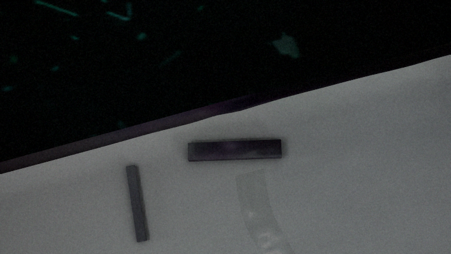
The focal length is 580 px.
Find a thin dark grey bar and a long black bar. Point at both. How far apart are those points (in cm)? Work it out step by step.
Thin dark grey bar: pixel (130, 170), depth ≈ 177.2 cm
Long black bar: pixel (205, 148), depth ≈ 176.4 cm
Offset across the image ≈ 23.7 cm
Depth offset = 177.2 - 176.4 = 0.8 cm
Straight-line distance = sqrt(offset across the image^2 + depth offset^2) = sqrt(23.7^2 + 0.8^2) = 23.7 cm
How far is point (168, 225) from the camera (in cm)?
173.4
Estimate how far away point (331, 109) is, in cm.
179.9
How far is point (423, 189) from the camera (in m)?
1.713
